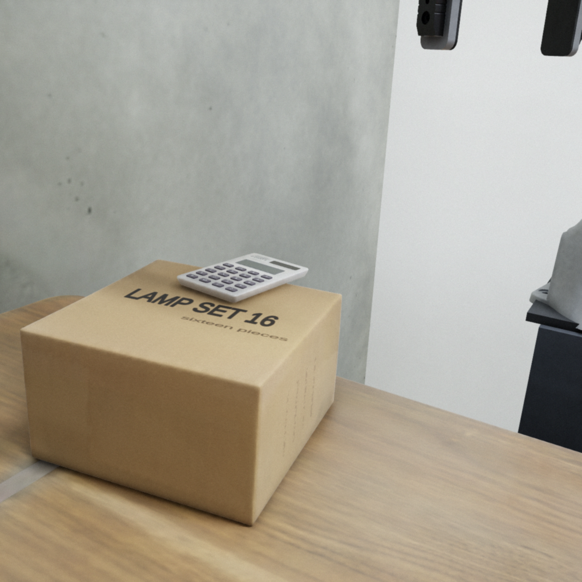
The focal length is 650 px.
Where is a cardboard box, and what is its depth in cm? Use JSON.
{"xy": [135, 411], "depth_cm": 36.5}
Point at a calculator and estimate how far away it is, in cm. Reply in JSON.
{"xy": [243, 272], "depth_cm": 47.2}
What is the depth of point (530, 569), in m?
0.341
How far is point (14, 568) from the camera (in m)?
0.323
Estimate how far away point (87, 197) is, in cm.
68.3
